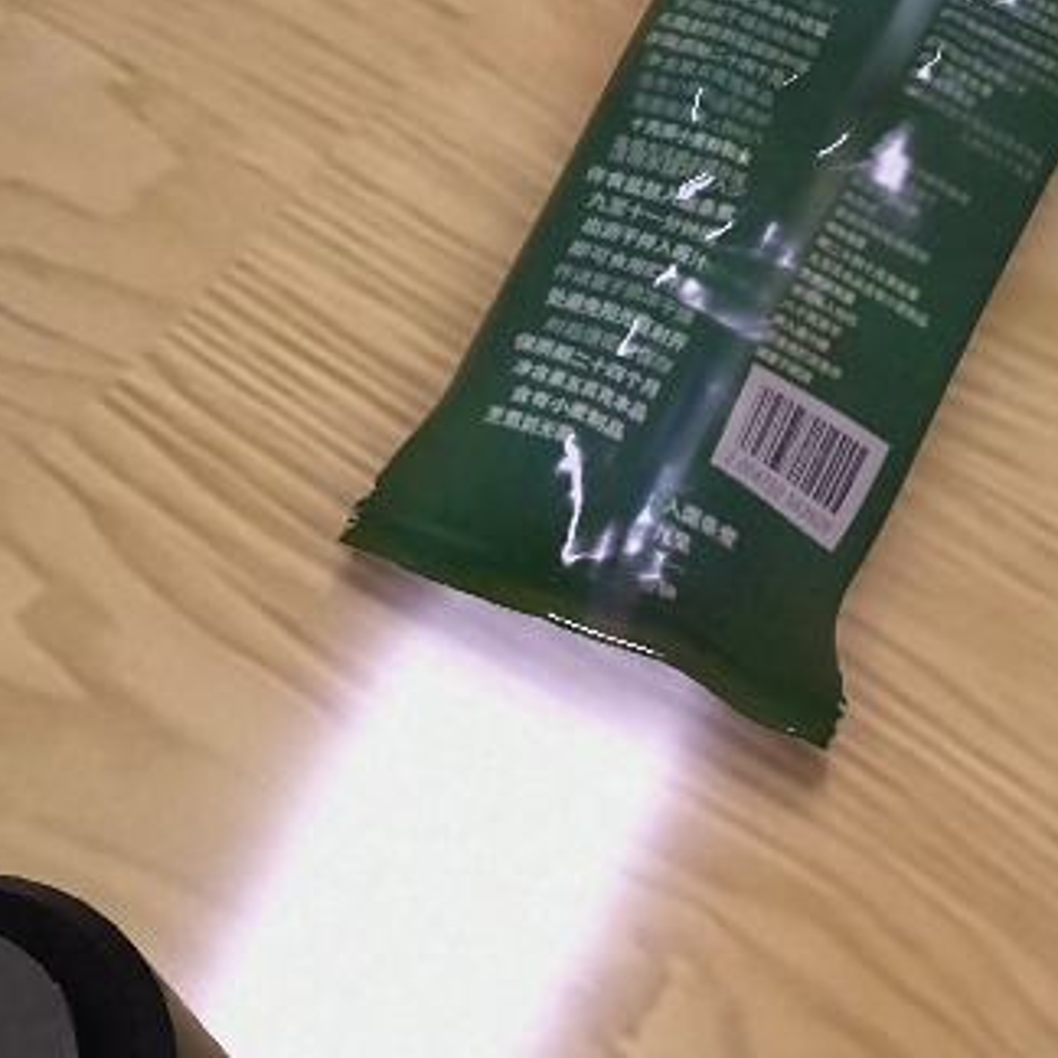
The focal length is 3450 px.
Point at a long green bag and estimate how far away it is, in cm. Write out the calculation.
Pixel: (909, 109)
Endpoints: (581, 133), (985, 308)
Apparent span = sqrt((985 - 581)^2 + (308 - 133)^2) = 440 px
True span ≈ 8.3 cm
Depth = focal length * true span / apparent span = 3450 * 8.3 / 440 = 65.1 cm
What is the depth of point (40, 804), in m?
0.610
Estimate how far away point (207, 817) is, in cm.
61.1
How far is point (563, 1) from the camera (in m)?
0.678
